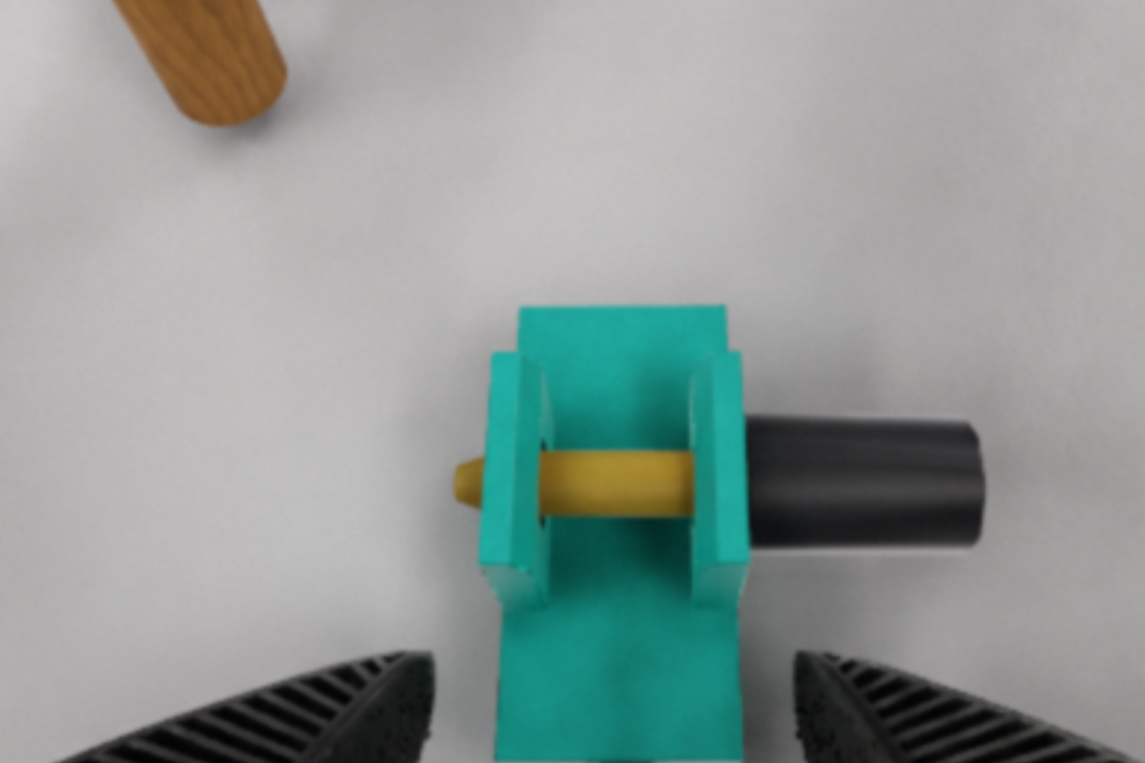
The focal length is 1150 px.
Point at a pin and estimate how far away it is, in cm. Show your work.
Position in the image: (868, 474)
Endpoints: (863, 414), (863, 555)
Size in the image = 555 - 414 = 141 px
True size ≈ 1.7 cm
Distance from the camera = focal length × true size / size in the image = 1150 × 1.7 / 141 = 13.9 cm
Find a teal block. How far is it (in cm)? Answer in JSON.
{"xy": [652, 666], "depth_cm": 14.3}
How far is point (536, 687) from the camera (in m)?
0.142
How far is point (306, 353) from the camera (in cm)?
19.9
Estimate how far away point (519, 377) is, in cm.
13.6
